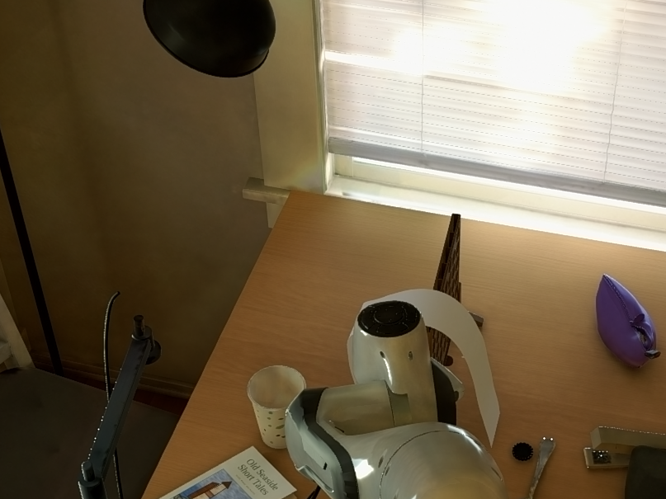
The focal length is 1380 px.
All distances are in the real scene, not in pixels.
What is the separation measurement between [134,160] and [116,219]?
186mm

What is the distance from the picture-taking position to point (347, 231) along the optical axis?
250.4cm

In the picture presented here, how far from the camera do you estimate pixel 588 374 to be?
223.2 cm

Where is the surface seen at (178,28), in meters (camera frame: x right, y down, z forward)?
(-0.226, -0.325, 2.029)

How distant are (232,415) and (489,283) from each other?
0.514 meters

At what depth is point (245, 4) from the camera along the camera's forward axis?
205.3 cm

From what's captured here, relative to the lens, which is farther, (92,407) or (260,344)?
(92,407)

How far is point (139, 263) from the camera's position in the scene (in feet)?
9.675

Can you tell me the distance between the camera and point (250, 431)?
217.5cm

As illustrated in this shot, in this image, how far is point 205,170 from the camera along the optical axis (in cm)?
270.0

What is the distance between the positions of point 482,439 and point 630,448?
227 millimetres

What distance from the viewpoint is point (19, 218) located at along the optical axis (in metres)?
2.625

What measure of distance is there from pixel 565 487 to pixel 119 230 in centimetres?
121.2

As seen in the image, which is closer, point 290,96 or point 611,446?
point 611,446

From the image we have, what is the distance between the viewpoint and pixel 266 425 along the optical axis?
210.5cm

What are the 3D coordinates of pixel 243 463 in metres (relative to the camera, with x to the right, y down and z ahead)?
(-0.135, 0.324, 2.097)

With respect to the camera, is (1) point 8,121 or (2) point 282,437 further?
(1) point 8,121
